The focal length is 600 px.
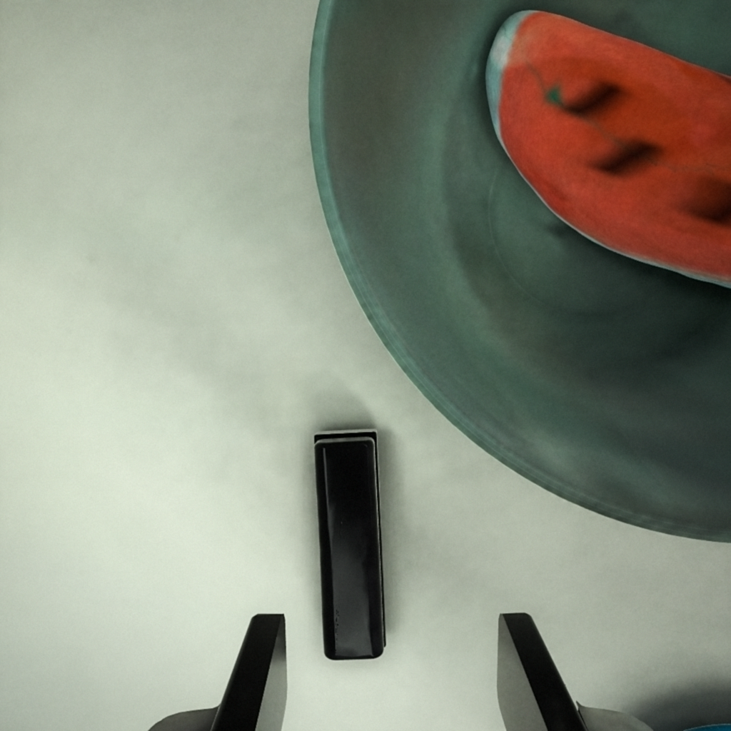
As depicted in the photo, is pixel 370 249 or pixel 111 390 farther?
pixel 111 390

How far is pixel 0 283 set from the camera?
201 mm

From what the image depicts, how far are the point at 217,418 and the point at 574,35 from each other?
0.153 m

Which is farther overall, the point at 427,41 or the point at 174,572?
the point at 174,572

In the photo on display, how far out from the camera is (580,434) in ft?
0.463

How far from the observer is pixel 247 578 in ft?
0.652

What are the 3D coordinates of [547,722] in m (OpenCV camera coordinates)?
(0.029, 0.057, 0.094)

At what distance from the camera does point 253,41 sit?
201mm

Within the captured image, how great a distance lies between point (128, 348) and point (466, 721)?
6.58 inches

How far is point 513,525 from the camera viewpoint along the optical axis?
0.198 m

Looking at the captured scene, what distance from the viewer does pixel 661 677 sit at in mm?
197

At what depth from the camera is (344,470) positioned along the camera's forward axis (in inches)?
6.97

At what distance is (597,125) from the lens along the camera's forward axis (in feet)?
0.493

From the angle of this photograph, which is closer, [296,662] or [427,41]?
[427,41]

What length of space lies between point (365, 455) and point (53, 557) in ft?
0.372

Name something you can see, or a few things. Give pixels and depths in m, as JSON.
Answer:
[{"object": "black rectangular block", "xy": [346, 488], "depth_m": 0.177}, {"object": "toy watermelon slice", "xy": [630, 112], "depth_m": 0.146}]

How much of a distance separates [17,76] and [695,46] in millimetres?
218

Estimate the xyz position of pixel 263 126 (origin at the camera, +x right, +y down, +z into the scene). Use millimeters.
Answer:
(-34, -80, 200)
